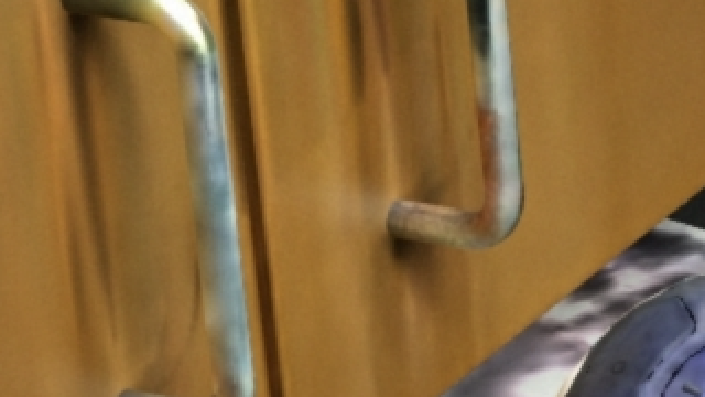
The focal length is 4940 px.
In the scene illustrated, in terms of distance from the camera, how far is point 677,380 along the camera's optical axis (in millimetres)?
891

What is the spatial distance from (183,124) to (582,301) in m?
0.348

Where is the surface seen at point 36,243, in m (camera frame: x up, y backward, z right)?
(-0.009, -1.036, -0.066)

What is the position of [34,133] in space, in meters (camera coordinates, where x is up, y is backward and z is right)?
(0.014, -1.030, -0.066)

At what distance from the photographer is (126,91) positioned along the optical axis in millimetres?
1056

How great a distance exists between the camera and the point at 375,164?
1143mm

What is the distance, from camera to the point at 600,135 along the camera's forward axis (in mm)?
1231

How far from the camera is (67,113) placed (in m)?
1.039

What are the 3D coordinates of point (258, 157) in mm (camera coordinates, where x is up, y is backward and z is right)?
(9, -1101, -21)

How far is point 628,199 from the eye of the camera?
1248mm

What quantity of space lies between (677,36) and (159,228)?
22.7 cm

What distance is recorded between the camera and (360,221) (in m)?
1.140

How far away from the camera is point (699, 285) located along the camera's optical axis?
2.971 ft

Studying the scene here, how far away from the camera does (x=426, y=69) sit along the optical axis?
1.156 m
